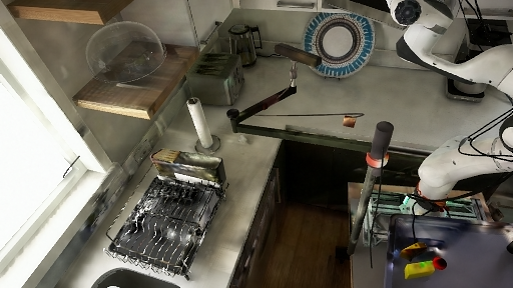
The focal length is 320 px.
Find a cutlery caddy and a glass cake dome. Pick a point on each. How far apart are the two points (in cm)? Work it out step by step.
Cutlery caddy: at (200, 169), depth ≈ 134.7 cm
Glass cake dome: at (123, 57), depth ≈ 103.9 cm
Offset in the image plane ≈ 43.7 cm
Depth offset = 134.7 - 103.9 = 30.8 cm
Total distance = √(offset in the image plane² + depth offset²) = √(43.7² + 30.8²) = 53.5 cm
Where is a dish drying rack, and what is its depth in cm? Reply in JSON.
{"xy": [160, 242], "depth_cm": 126.0}
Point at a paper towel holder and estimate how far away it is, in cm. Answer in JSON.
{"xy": [199, 116], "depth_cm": 150.0}
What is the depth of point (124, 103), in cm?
111.7
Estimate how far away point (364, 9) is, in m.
1.347
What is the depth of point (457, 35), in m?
1.753
